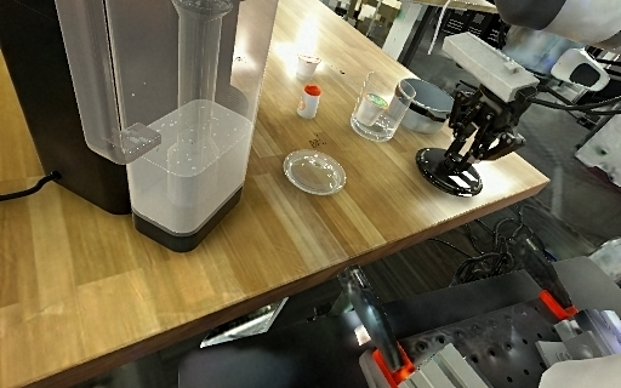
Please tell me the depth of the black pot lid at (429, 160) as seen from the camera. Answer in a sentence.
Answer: From the lens, the black pot lid at (429, 160) is about 58 centimetres away.
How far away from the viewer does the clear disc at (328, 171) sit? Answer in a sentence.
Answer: The distance from the camera to the clear disc at (328, 171) is 50 centimetres.
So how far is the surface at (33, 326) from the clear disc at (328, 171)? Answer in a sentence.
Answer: Between the surface at (33, 326) and the clear disc at (328, 171), the distance is 36 centimetres.
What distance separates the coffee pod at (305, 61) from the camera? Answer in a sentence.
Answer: The estimated depth of the coffee pod at (305, 61) from the camera is 68 centimetres.
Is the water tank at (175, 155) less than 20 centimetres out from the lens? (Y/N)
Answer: N
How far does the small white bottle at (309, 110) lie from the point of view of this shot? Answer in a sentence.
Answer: The small white bottle at (309, 110) is at a depth of 60 centimetres.
